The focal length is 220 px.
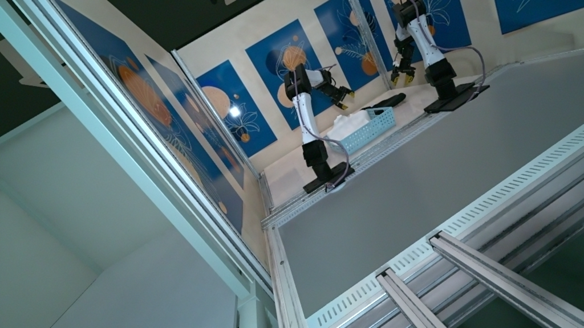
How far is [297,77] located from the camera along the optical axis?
0.845 m

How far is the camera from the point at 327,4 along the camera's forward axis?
1464mm

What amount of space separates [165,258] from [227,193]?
0.718 meters

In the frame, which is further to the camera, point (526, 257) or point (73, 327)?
point (73, 327)

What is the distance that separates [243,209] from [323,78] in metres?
0.714

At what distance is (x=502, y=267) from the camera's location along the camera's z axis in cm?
29.1

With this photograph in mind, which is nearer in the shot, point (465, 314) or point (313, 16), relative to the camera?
point (465, 314)

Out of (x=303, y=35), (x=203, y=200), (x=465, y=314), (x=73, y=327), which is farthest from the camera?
(x=303, y=35)

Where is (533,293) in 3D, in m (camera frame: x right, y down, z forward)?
(0.290, 0.156, 0.259)

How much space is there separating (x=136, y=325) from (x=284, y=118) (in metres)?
1.294

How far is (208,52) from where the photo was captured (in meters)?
1.377

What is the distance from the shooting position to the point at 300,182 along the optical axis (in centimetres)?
101.1

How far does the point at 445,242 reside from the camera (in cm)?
37.1

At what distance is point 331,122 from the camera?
5.375 ft

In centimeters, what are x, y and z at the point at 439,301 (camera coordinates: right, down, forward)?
(22.2, 20.8, 32.5)

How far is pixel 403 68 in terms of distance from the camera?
117.8cm

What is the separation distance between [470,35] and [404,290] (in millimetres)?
1212
